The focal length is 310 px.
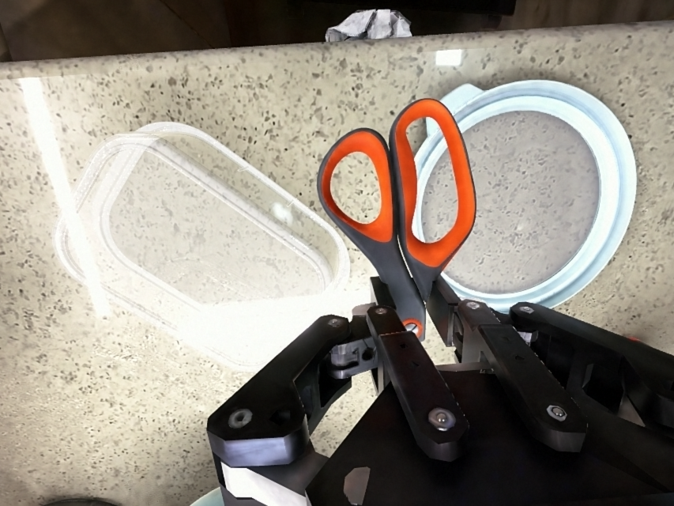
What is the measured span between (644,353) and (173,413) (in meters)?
0.36

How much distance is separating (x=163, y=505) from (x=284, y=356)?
38.4 centimetres

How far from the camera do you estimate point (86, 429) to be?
0.32 meters

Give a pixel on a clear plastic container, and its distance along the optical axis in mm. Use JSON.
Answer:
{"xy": [209, 279], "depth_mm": 210}

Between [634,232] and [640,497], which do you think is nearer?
[640,497]

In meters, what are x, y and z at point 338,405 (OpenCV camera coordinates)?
(0.003, 0.153, 0.310)

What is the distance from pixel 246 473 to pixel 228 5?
1214mm

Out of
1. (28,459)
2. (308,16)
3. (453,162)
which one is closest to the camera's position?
(453,162)

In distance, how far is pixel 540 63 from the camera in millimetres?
223

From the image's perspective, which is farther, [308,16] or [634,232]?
[308,16]

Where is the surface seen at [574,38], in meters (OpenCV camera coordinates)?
(0.177, -0.159, 0.219)

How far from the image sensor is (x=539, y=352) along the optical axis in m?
0.12

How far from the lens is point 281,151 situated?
24.3 centimetres

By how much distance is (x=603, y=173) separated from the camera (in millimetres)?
240

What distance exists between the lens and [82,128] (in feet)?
0.79

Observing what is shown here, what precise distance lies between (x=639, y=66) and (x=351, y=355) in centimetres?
30.8

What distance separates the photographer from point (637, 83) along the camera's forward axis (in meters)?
0.23

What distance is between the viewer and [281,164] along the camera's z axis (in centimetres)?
24.6
